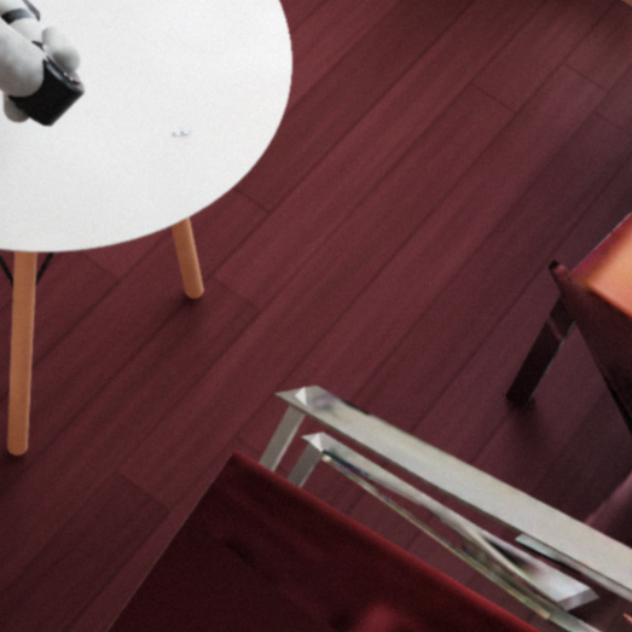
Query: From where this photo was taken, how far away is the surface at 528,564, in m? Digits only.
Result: 2.59
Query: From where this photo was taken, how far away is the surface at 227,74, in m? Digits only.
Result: 2.53
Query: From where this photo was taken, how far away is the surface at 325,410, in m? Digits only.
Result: 2.58
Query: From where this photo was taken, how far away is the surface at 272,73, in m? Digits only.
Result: 2.54
